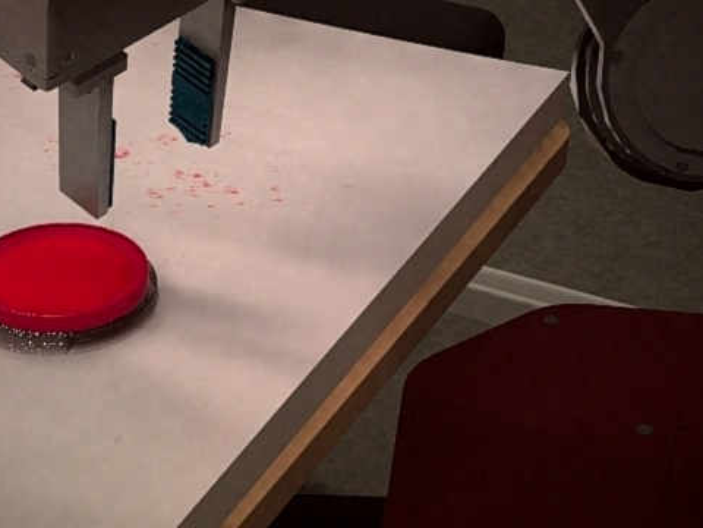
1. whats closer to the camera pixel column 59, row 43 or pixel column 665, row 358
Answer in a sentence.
It looks like pixel column 59, row 43 is nearer.
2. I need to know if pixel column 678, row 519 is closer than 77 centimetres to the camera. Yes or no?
no
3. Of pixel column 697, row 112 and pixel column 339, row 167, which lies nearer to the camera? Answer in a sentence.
It's pixel column 697, row 112.
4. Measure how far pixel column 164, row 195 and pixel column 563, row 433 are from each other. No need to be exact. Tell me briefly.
~59 centimetres
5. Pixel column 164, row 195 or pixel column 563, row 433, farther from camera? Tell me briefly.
Pixel column 563, row 433.
